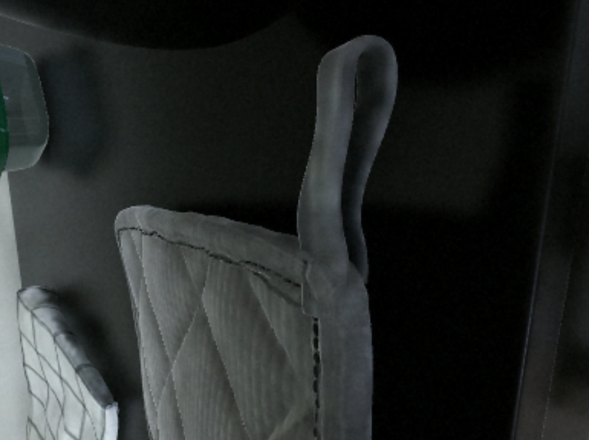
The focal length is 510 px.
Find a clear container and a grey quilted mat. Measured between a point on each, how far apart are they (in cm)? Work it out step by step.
Clear container: at (32, 141), depth ≈ 35.4 cm
Grey quilted mat: at (234, 339), depth ≈ 13.5 cm
Difference across the image ≈ 19.5 cm
Depth difference = 35.4 − 13.5 = 21.9 cm
Straight-line distance = √(difference across the image² + depth difference²) = √(19.5² + 21.9²) = 29.3 cm
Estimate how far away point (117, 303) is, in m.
0.314
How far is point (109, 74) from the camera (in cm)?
26.9
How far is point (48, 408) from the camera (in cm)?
44.1
